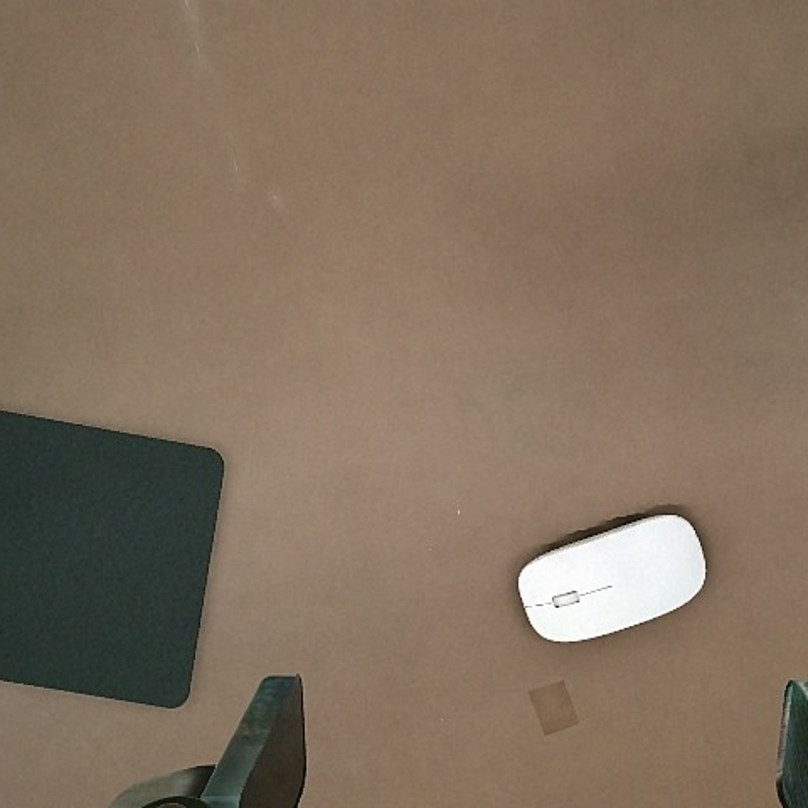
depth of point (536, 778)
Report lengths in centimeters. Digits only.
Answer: 55
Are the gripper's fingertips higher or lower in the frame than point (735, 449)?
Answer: lower
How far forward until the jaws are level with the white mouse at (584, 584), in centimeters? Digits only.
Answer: 33
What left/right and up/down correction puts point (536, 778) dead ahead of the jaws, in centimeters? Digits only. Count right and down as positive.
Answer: (+1, +25)
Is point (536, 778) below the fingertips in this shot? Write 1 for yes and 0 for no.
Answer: 1
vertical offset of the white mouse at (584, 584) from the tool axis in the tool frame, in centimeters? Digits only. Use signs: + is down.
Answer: +11
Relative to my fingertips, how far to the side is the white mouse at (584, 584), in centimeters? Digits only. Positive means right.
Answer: +4
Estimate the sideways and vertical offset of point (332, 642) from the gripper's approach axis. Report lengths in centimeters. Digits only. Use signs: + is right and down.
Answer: (-12, +16)
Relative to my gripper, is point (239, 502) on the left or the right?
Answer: left
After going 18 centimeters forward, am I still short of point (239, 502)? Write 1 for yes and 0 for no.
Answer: 1
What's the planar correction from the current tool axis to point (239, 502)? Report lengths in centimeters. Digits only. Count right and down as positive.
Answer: (-17, +7)
